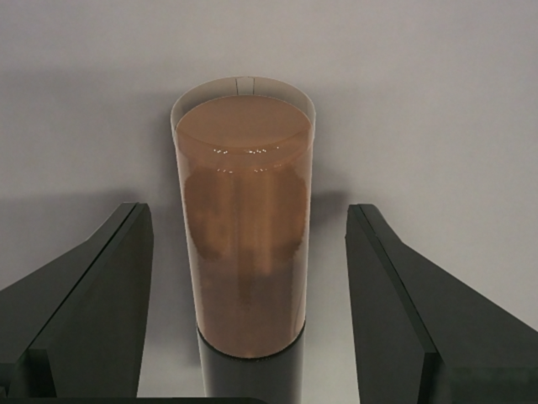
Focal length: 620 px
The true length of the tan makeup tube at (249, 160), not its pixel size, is 7 centimeters.
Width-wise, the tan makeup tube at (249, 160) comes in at 3 centimeters.
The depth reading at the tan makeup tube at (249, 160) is 13 centimeters.
